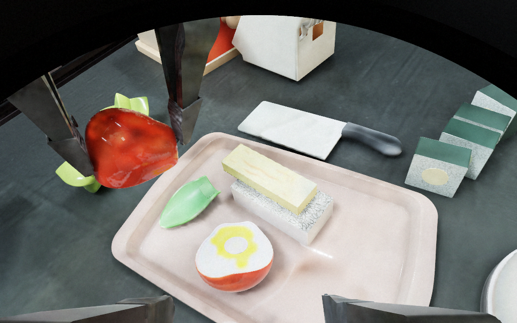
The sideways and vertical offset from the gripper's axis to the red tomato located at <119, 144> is 0.07 m left and 0.07 m up.
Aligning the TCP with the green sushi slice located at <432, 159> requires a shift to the right.
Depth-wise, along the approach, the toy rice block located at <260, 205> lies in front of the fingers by 0.10 m.
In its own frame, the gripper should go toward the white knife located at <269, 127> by 0.02 m right and 0.09 m up.
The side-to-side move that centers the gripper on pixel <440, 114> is 0.18 m right.
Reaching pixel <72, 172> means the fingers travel 0.16 m left, 0.05 m up and 0.14 m forward.
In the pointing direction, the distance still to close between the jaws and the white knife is 0.19 m.
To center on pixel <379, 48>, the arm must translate right.
